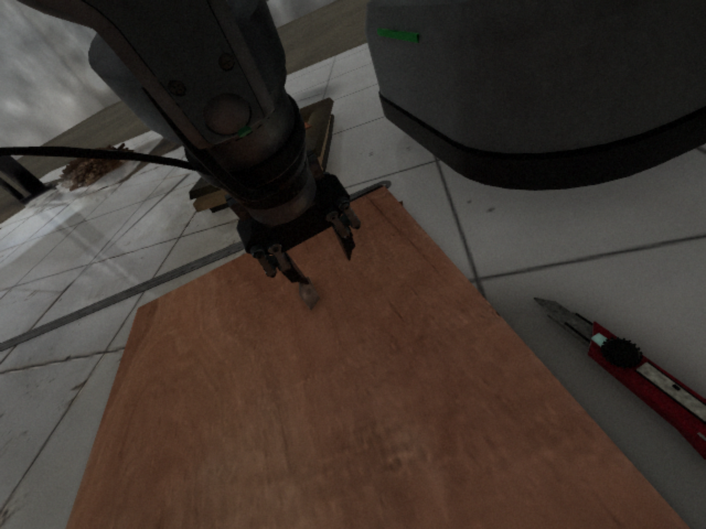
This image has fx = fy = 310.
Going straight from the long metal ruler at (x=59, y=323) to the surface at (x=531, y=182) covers 896 millimetres.
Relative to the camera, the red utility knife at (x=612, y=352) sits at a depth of 252 millimetres.
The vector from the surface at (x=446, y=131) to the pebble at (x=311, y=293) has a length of 290 millimetres.
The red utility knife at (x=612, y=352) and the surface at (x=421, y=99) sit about 391 millimetres from each other.
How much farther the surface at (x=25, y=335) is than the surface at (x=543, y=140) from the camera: 334 millimetres.
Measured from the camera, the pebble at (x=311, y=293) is 427 millimetres away.
